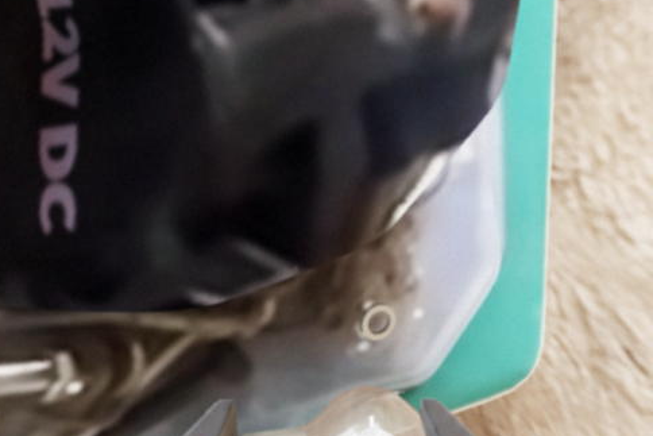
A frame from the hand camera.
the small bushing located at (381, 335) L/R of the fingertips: right
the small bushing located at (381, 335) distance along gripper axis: 4 centimeters
